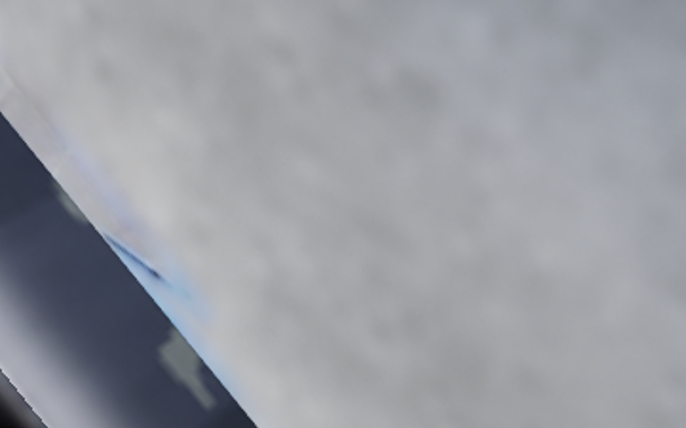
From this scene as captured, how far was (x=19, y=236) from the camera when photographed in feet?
0.517

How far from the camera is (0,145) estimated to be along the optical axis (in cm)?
16.3

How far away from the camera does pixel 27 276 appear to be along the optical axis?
0.509ft

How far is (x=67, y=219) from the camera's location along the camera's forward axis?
162 mm

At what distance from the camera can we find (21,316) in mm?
152
